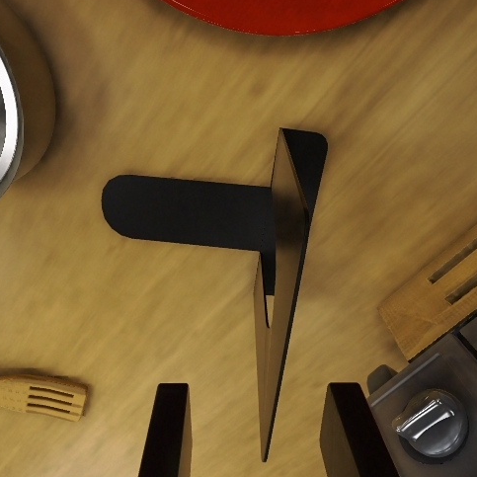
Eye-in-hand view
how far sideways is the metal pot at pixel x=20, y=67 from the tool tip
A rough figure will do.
Left by 11cm.
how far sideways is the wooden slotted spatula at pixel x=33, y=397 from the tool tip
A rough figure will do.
Left by 18cm.
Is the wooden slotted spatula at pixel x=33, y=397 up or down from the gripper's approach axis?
Down.
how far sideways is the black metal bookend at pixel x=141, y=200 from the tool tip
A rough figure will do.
Left by 7cm.
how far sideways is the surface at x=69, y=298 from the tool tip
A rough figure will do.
Left by 13cm.
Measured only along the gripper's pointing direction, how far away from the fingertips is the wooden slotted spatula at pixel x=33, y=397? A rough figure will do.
About 19cm.
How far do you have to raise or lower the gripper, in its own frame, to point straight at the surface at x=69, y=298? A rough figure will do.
Down by 8cm.
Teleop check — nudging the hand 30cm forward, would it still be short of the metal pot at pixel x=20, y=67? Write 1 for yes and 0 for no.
0
